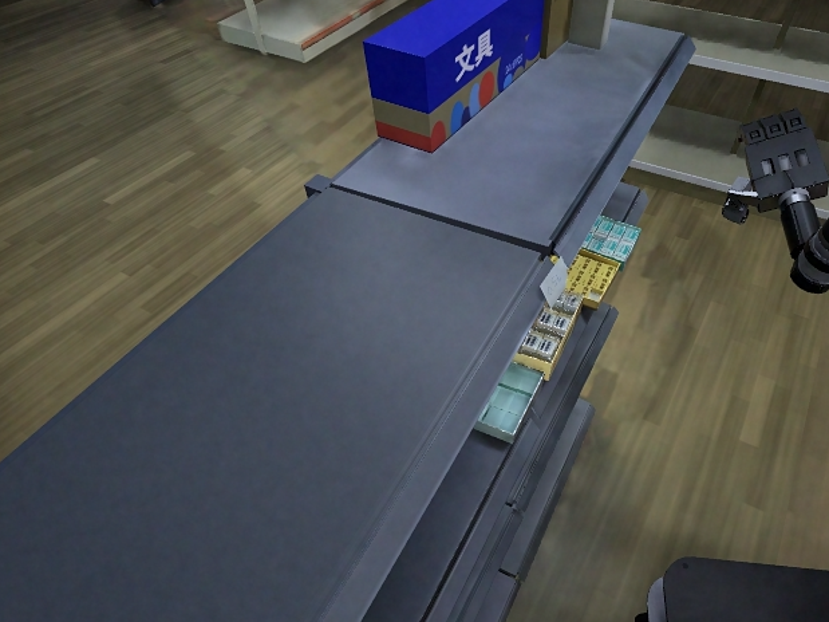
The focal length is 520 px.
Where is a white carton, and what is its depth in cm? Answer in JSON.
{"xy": [588, 34], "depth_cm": 90.7}
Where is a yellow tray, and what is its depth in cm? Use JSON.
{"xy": [537, 365], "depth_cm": 85.3}
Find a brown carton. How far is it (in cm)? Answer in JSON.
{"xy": [553, 35], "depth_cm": 88.1}
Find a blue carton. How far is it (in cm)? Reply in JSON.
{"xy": [419, 63], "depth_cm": 62.2}
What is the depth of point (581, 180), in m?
0.677
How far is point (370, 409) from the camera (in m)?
0.459
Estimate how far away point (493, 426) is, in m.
0.786
